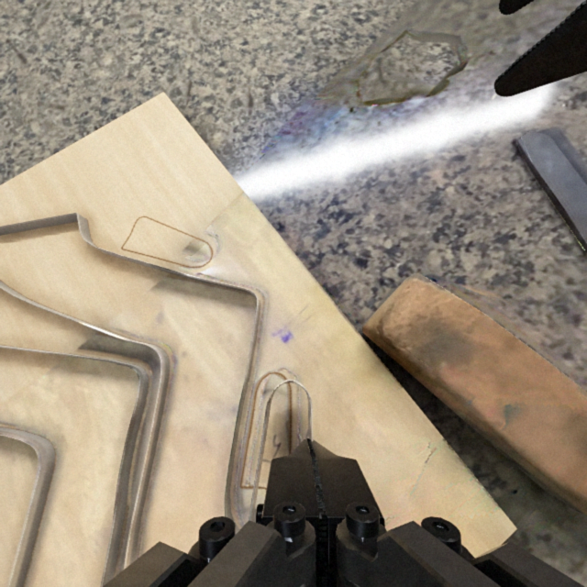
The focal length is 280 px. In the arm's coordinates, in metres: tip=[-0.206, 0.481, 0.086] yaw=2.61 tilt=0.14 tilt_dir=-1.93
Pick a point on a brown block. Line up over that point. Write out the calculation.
Brown block: at (443, 339)
Where the gripper would land: (306, 431)
Gap right in the image ≈ 0.068 m
Gap up in the image ≈ 0.045 m
Image right, in the arm's axes = (cos(yaw), sin(yaw)) = (cos(2.61), sin(2.61)) = (-0.862, 0.507)
Image up, in the arm's axes = (-sin(yaw), cos(yaw)) = (-0.507, -0.862)
Move = gap right × image right + gap up × image up = 0.068 × (-0.862, 0.507) + 0.045 × (-0.507, -0.862) = (-0.081, -0.004) m
New position = tip + move = (-0.206, 0.481) + (-0.081, -0.004) = (-0.287, 0.477) m
Length of the move = √((-0.081)² + (-0.004)²) = 0.081 m
Lined up before moving (within 0.02 m)? 0.081 ≥ 0.02, so no
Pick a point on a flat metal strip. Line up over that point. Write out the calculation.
Flat metal strip: at (559, 185)
Where the gripper would land: (306, 431)
Gap right in the image ≈ 0.170 m
Gap up in the image ≈ 0.149 m
Image right, in the arm's axes = (cos(yaw), sin(yaw)) = (cos(2.61), sin(2.61)) = (-0.862, 0.507)
Image up, in the arm's axes = (-sin(yaw), cos(yaw)) = (-0.507, -0.862)
Move = gap right × image right + gap up × image up = 0.170 × (-0.862, 0.507) + 0.149 × (-0.507, -0.862) = (-0.222, -0.042) m
New position = tip + move = (-0.206, 0.481) + (-0.222, -0.042) = (-0.428, 0.439) m
Length of the move = √((-0.222)² + (-0.042)²) = 0.226 m
Lined up before moving (within 0.02 m)? 0.226 ≥ 0.02, so no
